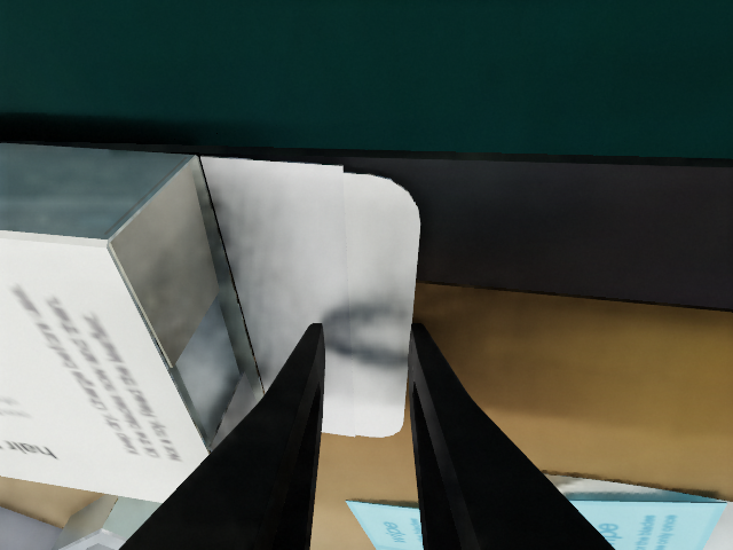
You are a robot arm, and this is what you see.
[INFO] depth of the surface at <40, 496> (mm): 262
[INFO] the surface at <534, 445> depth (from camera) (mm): 144
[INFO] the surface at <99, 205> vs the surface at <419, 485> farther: surface at <419, 485>
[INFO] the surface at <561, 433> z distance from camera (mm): 137
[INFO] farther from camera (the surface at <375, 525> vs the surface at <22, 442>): surface at <375, 525>
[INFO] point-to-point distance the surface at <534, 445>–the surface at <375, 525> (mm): 101
